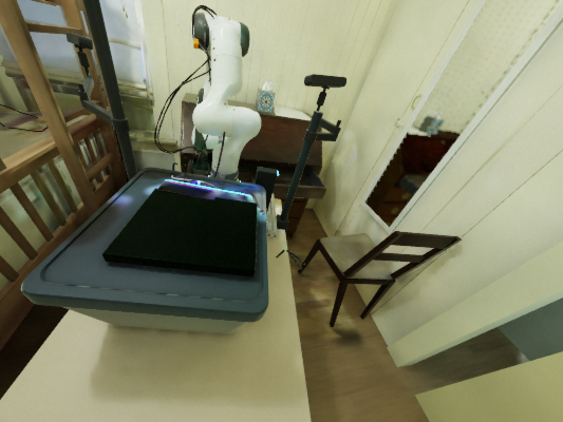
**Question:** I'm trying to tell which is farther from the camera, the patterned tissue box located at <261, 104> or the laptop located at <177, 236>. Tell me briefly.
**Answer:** I'd go with the patterned tissue box.

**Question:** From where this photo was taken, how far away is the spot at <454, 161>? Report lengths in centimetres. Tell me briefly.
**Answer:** I'd estimate 111.4 cm.

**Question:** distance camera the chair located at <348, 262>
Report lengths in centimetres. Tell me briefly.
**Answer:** 131.4 cm.

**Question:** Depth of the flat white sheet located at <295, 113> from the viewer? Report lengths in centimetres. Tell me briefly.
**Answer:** It's 161.3 cm away.

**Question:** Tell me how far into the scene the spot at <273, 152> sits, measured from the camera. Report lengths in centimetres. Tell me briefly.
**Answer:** Maybe 138.1 cm.

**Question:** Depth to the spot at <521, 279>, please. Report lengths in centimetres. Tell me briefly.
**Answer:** Roughly 87.4 cm.

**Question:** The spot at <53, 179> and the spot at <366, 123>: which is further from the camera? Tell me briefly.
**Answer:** The spot at <366, 123>.

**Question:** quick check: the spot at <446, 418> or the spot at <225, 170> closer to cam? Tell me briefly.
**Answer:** Pretty sure it's the spot at <225, 170>.

